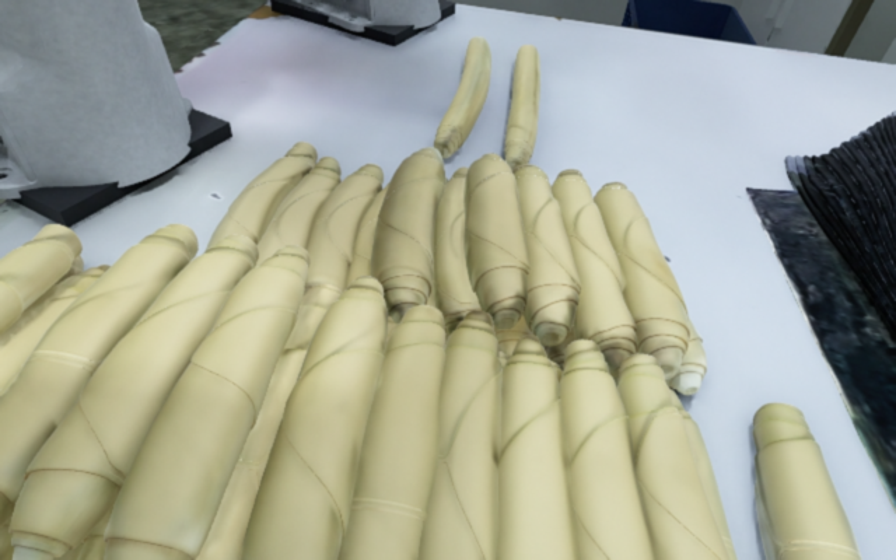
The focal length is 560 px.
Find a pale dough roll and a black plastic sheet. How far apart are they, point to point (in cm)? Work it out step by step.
Pale dough roll: at (623, 219), depth ≈ 39.9 cm
Black plastic sheet: at (836, 317), depth ≈ 41.8 cm
Difference in the image plane ≈ 17.9 cm
Depth difference = 41.8 − 39.9 = 1.9 cm
Total distance = √(difference in the image plane² + depth difference²) = √(17.9² + 1.9²) = 18.0 cm
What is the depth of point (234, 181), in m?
0.486
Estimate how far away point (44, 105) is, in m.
0.400
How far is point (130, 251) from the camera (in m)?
0.298
